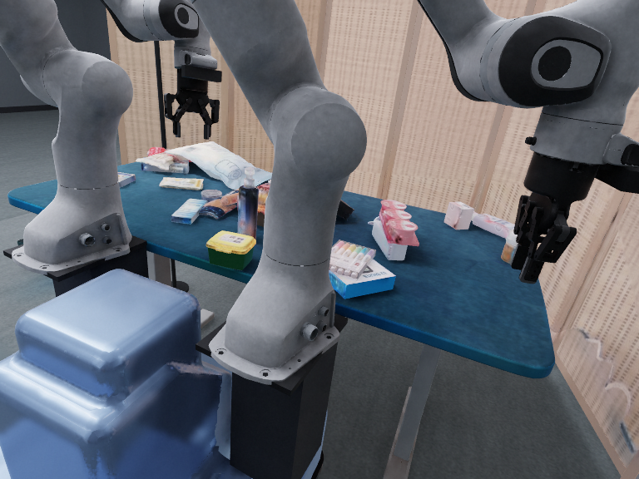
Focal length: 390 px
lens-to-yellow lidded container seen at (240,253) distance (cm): 80.9
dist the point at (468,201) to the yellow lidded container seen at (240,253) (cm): 139.9
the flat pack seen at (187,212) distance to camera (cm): 104.9
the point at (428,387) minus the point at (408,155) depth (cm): -85.6
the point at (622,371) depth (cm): 135.1
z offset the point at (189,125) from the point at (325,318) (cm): 143.8
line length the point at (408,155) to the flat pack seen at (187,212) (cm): 128.4
